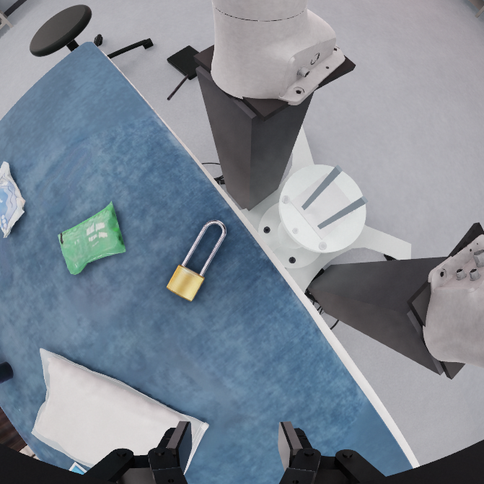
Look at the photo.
Find the true width of the gold padlock @ (179, 283). I need it in inches.
Answer: about 1.2 inches
Distance of the black square slab @ (188, 71) from the lens in inches?
Answer: about 40.5 inches
what depth is the green sachet @ (89, 242) at
I need it in inches.
Answer: about 13.1 inches
Identify the one closer to the camera: the gold padlock @ (179, 283) or the stool @ (47, 39).
Answer: the gold padlock
Tell me the distance between the gold padlock @ (179, 283) and the green sachet @ (89, 242). I need it in inches.
Answer: about 5.6 inches
